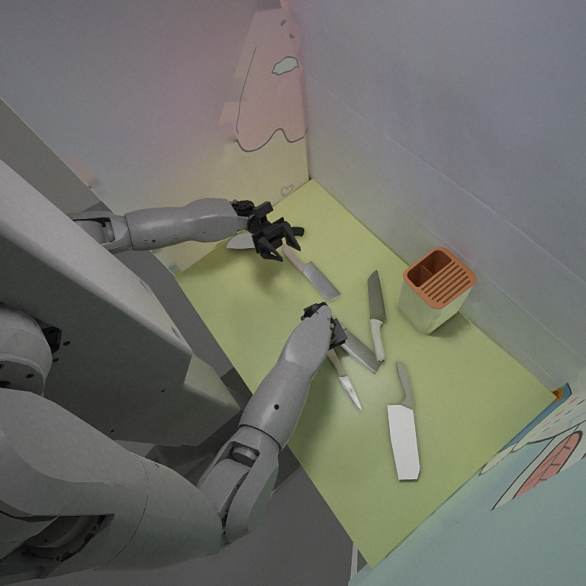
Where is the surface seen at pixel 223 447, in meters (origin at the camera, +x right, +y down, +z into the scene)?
(-0.126, 0.278, 0.671)

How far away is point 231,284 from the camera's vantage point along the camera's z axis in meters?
1.263

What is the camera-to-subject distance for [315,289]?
120.3cm

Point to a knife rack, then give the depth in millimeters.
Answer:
(422, 282), 1046 millimeters

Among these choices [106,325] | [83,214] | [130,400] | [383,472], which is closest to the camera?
[106,325]

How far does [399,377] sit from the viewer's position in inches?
40.73

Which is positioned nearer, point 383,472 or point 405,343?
point 383,472

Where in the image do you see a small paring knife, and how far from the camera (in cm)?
[334, 358], 108.8 cm

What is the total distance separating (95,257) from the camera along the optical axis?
0.489 m

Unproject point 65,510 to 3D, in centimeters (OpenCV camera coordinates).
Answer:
(-17.5, 16.7, 28.6)

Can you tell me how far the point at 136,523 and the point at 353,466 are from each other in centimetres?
71.1

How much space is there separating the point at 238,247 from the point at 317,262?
284 mm

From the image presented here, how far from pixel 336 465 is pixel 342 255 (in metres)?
0.633

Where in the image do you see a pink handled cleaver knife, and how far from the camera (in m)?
(316, 281), 1.207 m

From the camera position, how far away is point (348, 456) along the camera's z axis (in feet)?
3.228

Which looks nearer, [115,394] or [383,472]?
[115,394]

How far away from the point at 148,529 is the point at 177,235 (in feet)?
2.321

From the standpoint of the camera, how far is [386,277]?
1.181 m

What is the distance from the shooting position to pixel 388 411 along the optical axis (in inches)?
39.54

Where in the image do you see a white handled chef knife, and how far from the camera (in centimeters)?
(373, 301), 114.7 centimeters

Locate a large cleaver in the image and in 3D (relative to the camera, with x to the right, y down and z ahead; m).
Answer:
[406, 430], at (0.297, 0.361, 0.977)

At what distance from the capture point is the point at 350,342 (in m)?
1.103
